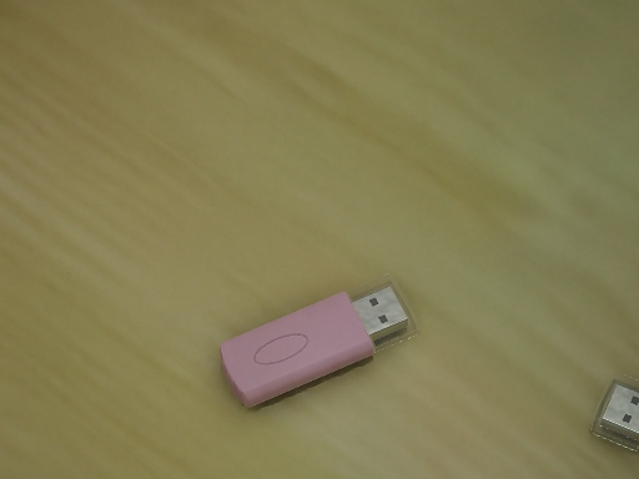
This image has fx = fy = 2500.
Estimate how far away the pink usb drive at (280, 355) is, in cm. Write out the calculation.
Real size ≈ 4.1 cm
Endpoints: (226, 379), (361, 321)
Apparent size = √((361 − 226)² + (379 − 321)²) = 147 px
Depth = focal length × real size / apparent size = 2500 × 4.1 / 147 = 69.7 cm
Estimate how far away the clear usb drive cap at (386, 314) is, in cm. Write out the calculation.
Real size ≈ 1.9 cm
Endpoints: (370, 280), (399, 342)
Apparent size = √((399 − 370)² + (342 − 280)²) = 68 px
Depth = focal length × real size / apparent size = 2500 × 1.9 / 68 = 69.9 cm
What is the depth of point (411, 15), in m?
0.760
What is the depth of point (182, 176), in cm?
73.4
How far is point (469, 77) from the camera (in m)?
0.749
